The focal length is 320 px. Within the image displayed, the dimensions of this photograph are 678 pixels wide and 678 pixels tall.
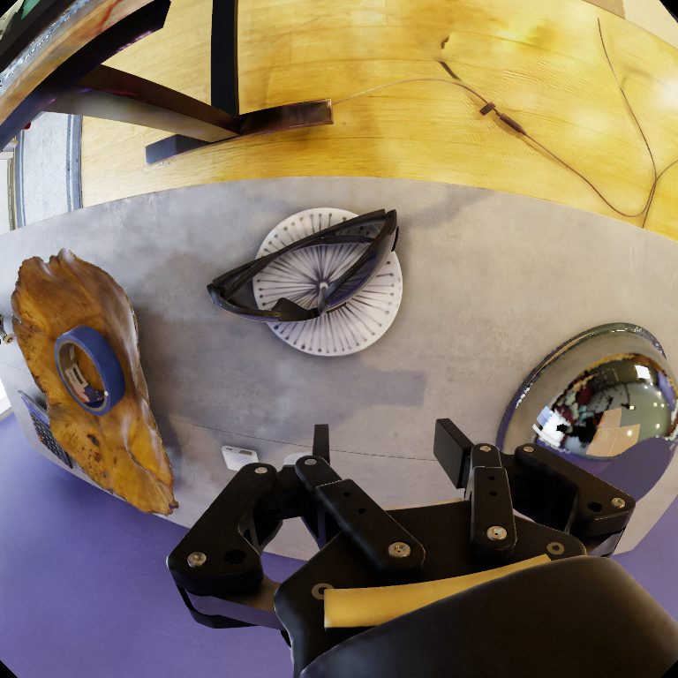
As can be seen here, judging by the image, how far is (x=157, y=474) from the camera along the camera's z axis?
274mm

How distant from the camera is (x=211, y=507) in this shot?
0.083 m

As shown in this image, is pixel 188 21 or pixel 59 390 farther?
pixel 188 21

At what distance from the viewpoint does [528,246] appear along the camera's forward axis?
0.185m

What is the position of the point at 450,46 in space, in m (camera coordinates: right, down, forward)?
(0.341, -0.893, 0.651)

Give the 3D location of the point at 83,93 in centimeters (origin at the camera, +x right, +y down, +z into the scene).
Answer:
(-38.4, -36.9, 27.0)

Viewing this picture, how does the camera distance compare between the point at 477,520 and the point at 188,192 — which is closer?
the point at 477,520

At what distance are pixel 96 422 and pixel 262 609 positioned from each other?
0.382 meters

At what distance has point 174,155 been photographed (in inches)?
31.39

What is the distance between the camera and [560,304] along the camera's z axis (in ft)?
0.639

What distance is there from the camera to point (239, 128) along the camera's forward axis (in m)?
0.738

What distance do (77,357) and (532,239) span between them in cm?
44.8

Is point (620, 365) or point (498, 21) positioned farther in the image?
point (498, 21)

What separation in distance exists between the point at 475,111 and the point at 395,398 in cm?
94.1

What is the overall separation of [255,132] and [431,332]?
82.5cm

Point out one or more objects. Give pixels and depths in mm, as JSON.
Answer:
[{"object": "wooden tray", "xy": [120, 456], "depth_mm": 311}, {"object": "black sunglasses", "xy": [363, 275], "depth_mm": 176}, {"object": "blue tape roll", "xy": [62, 350], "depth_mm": 251}]

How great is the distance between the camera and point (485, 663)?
2.0 centimetres

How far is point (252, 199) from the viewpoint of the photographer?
0.671 feet
